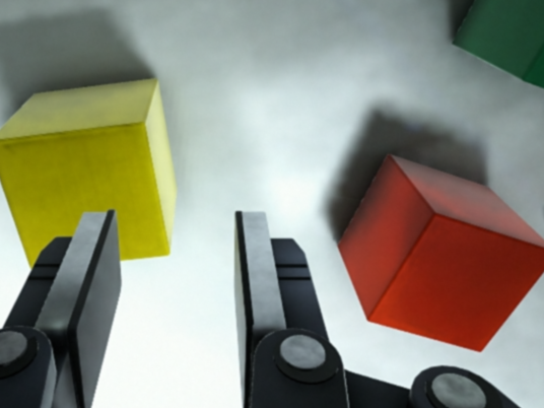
**Question:** How far is the red block at column 431, row 265 in front of your fingers, counting only the gripper's forward direction? Answer in millimeters. Answer in a sentence.
**Answer:** Ignoring sideways offset, the red block at column 431, row 265 is ahead of the fingertips along the gripper's pointing direction by 51 mm.

**Question:** How far is the surface at column 524, row 374 from the end of the gripper fingers? Answer in millimeters. Reply in plain English.
**Answer:** Distance from the fingertips to the surface at column 524, row 374: 250 mm.

**Question:** How far is the red block at column 431, row 265 laterally from where the fingertips are? Answer in millimeters. Answer in a sentence.
**Answer:** Taken left-right from the claw, the red block at column 431, row 265 is located 85 mm right.

